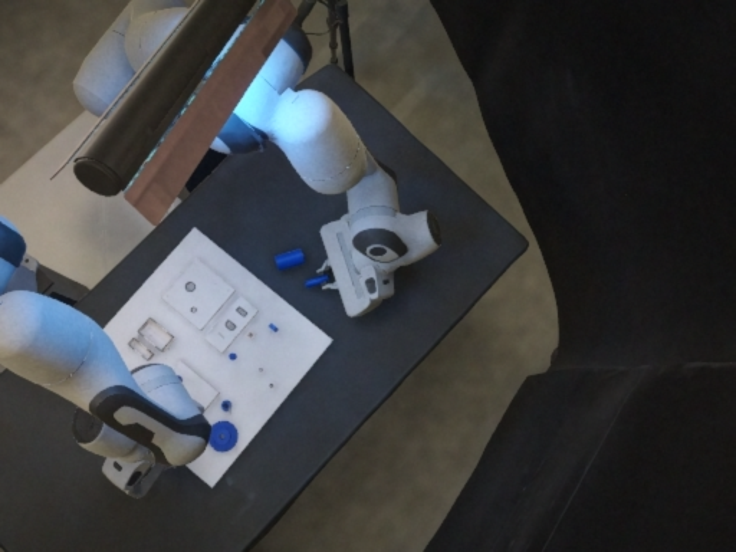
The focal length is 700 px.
How far away from the viewer does the large blue cylinder at (298, 259) sit? Give it in centimeters.
Answer:
roughly 148 cm
How far away from the viewer does the light fixture at (108, 174) sit? Give it in centimeters.
Answer:
roughly 64 cm
How far away from the viewer does the large blue gear at (217, 433) sit? Give it in centimeters.
Answer:
roughly 141 cm
